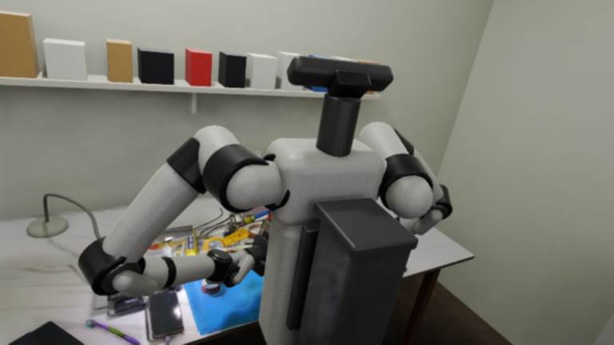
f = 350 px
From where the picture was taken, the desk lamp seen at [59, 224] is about 1.21 m away.
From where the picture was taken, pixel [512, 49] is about 1.88 m away.
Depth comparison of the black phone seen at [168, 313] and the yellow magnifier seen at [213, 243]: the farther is the yellow magnifier.
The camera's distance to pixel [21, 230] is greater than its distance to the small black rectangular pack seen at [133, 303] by 0.23 m.
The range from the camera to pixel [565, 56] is 1.67 m.
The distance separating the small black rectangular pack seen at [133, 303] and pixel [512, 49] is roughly 2.06 m.
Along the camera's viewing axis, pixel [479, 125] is 2.07 m out.
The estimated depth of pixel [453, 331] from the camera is 2.01 m.
